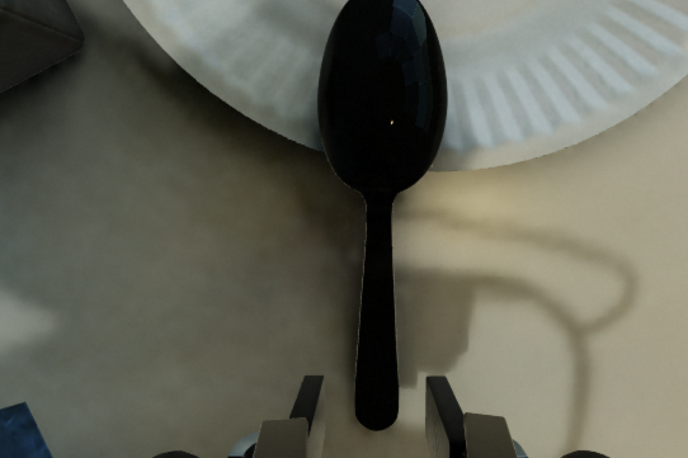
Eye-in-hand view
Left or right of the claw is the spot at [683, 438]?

Right.

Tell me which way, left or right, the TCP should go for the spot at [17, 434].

Left.

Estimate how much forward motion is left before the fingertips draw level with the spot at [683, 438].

Approximately 27 millimetres.

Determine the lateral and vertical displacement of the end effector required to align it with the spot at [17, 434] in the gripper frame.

150 millimetres left and 27 millimetres down.

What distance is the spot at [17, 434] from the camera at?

Approximately 156 millimetres.

